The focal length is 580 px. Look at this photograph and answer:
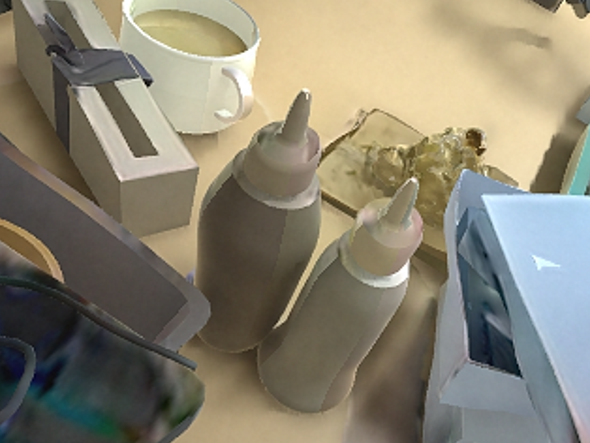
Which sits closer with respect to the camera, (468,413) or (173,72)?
(468,413)

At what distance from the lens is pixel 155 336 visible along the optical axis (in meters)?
0.277

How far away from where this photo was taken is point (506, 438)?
271mm

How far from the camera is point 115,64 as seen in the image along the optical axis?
0.360m

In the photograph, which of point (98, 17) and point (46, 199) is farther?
point (98, 17)

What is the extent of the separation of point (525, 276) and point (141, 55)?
26.9cm

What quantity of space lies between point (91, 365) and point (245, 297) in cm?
8.4

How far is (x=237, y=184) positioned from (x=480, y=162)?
219 millimetres

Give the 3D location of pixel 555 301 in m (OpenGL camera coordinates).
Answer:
(0.112, -0.034, -0.240)

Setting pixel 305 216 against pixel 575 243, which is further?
pixel 575 243

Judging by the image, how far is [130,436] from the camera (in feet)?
0.608

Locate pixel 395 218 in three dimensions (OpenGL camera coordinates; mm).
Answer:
(38, 1, -219)

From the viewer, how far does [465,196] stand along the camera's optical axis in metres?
0.345

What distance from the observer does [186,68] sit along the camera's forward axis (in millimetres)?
380

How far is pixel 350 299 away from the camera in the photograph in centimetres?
23.6

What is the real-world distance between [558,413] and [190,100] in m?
0.290

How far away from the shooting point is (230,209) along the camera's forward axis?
24.4cm
